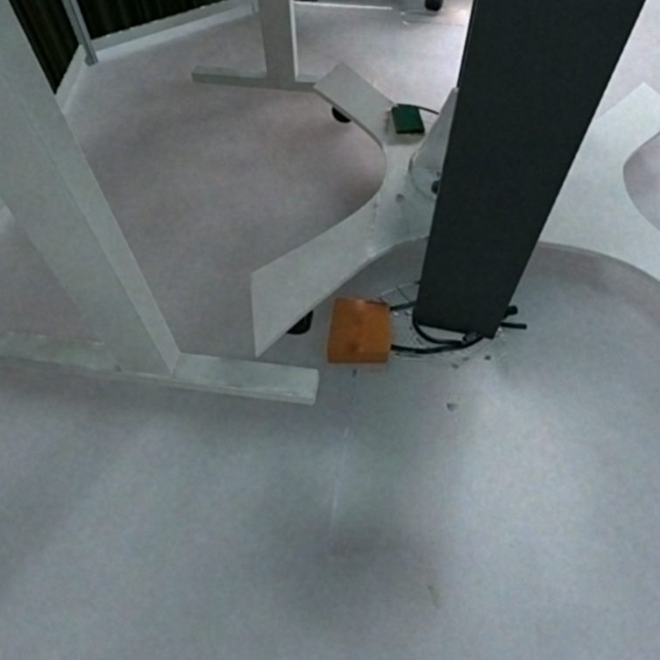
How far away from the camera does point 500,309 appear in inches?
28.85

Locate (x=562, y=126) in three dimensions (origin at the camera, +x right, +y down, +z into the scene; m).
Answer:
(0.247, -0.217, 0.479)

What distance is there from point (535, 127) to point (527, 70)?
6.3cm

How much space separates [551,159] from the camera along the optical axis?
0.512m

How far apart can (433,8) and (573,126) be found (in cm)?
145.8

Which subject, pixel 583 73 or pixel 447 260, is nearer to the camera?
pixel 583 73

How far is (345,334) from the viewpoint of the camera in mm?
763

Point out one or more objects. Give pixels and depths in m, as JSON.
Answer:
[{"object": "orange block", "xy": [360, 321], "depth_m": 0.778}]

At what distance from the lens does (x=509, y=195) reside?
1.846 ft

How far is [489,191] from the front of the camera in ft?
1.857

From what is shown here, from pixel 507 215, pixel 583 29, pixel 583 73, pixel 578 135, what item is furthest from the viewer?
pixel 507 215

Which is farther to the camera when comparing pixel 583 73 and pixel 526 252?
pixel 526 252

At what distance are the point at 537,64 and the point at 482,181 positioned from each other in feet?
0.474

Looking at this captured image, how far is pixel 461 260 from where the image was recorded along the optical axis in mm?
671

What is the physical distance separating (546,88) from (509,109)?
39 millimetres

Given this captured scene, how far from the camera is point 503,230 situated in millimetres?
609

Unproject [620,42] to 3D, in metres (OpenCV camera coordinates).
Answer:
(0.266, -0.264, 0.405)

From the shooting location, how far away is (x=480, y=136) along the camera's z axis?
51.2 centimetres
